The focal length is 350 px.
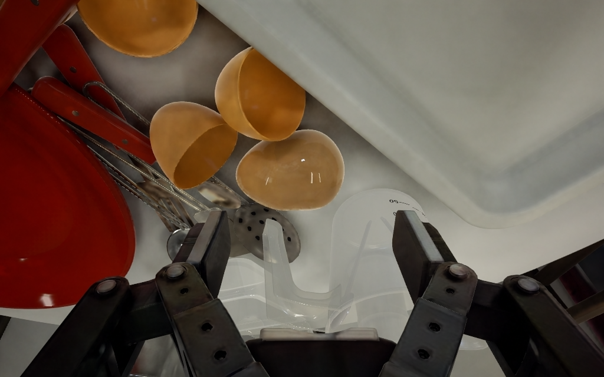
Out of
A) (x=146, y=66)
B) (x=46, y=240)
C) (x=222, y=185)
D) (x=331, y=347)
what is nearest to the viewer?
(x=331, y=347)

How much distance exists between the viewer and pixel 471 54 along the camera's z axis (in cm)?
17.3

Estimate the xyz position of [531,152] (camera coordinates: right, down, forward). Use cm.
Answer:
(14.0, -2.2, 21.2)

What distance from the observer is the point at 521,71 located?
179 millimetres

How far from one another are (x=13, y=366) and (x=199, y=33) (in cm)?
77.0

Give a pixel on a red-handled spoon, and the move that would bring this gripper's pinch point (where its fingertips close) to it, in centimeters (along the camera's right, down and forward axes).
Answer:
[141,148], offset (-9.5, -3.6, 3.4)

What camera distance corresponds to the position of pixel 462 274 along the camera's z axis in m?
0.107

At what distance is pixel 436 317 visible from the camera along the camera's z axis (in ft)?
0.286

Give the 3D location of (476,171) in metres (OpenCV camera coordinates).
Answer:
(0.111, -0.011, 0.220)

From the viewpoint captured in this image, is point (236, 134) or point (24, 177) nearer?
point (236, 134)

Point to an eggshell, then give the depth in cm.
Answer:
(193, 133), 16.6 cm

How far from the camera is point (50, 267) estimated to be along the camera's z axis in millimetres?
285

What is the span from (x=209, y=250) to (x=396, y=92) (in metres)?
0.128

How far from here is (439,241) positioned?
5.21 inches

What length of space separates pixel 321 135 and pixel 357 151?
4.0 centimetres

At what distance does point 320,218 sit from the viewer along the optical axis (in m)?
0.259

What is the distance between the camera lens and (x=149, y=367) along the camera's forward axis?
296 millimetres

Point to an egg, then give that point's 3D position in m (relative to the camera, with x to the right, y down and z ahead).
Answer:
(292,181), at (-0.005, -0.004, 0.178)

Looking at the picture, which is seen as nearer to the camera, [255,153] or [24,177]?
[255,153]

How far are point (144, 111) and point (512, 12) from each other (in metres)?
0.197
